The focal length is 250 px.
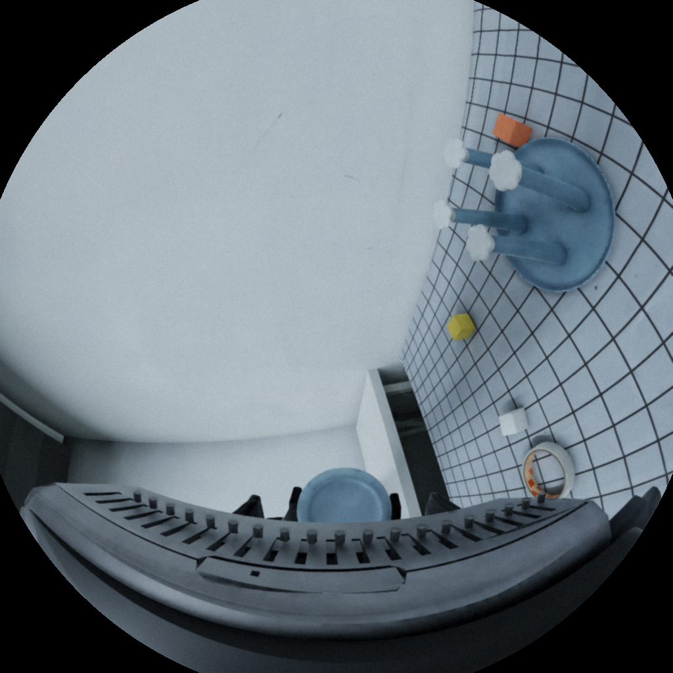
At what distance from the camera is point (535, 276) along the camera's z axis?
23.6cm

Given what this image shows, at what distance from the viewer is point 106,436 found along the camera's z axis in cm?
101.4

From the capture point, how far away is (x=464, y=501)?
43.2 centimetres

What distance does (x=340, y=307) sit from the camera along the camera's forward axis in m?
0.57

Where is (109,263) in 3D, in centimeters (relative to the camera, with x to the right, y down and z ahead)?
(-45.0, -14.5, 33.6)

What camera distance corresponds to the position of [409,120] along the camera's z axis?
10.66 inches

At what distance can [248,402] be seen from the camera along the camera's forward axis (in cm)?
86.7

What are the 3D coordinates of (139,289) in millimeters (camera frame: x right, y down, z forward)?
(-413, -99, 406)

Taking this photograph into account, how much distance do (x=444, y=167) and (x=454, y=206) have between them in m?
0.07

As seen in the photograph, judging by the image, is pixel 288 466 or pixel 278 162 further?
pixel 288 466

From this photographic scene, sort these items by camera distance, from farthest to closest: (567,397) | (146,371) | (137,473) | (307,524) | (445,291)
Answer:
(137,473)
(146,371)
(445,291)
(567,397)
(307,524)

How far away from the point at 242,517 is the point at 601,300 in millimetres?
312

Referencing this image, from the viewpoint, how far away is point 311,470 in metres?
1.12

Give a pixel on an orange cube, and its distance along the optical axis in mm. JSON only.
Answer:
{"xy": [510, 129], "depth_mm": 168}

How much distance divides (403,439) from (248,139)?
1.35m

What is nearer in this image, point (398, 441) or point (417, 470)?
point (398, 441)

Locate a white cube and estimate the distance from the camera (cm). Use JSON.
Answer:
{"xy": [512, 418], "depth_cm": 27.5}

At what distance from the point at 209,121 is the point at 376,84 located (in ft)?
0.79

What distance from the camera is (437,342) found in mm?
533

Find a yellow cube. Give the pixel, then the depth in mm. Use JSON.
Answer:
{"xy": [457, 326], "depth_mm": 393}

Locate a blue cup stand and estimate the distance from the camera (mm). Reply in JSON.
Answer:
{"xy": [567, 210], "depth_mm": 162}
